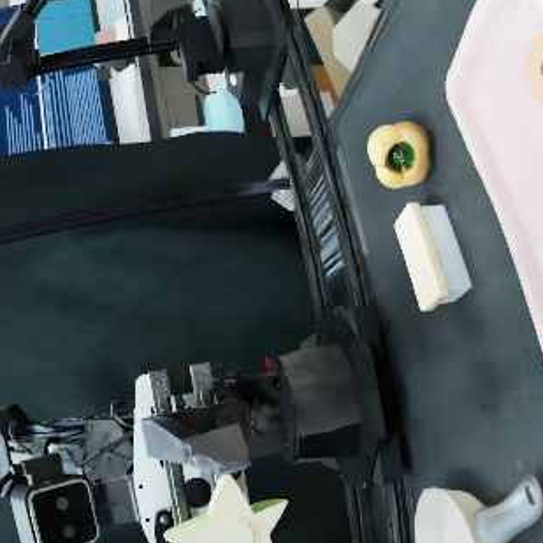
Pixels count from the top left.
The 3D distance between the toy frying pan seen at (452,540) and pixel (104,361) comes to 54 centimetres.
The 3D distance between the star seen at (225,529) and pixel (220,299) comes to 60 centimetres.
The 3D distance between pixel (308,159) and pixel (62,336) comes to 44 centimetres.
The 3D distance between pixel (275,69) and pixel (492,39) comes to 47 centimetres.
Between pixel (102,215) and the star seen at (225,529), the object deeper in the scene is pixel (102,215).
